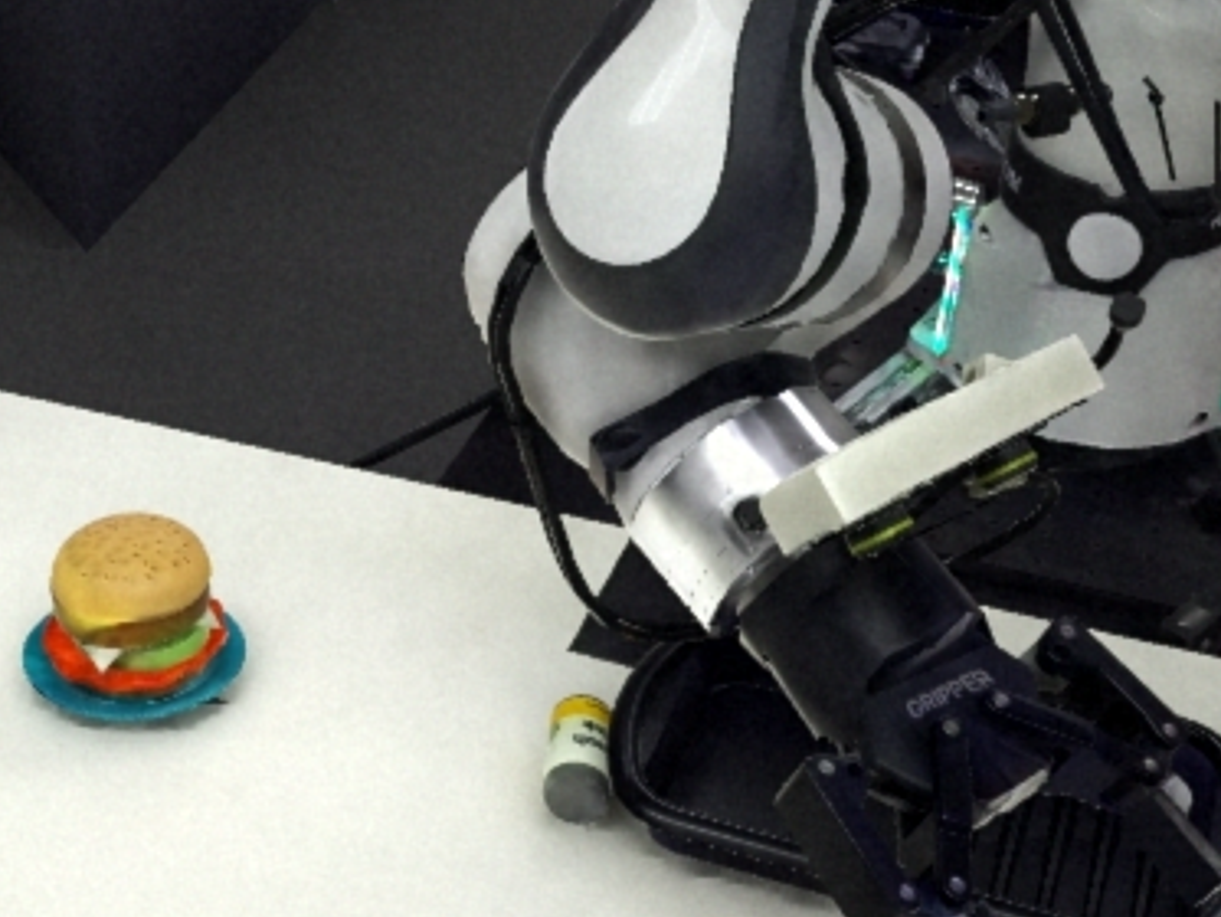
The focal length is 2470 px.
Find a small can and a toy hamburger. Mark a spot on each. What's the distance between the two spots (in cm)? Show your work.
Small can: pixel (574, 718), depth ≈ 102.2 cm
Toy hamburger: pixel (96, 561), depth ≈ 105.0 cm
Gap in the image plane ≈ 20.9 cm
Depth gap = 105.0 - 102.2 = 2.8 cm
Total distance = √(gap in the image plane² + depth gap²) = √(20.9² + 2.8²) = 21.1 cm
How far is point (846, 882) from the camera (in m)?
0.808
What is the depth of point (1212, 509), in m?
1.247
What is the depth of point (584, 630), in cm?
112.1
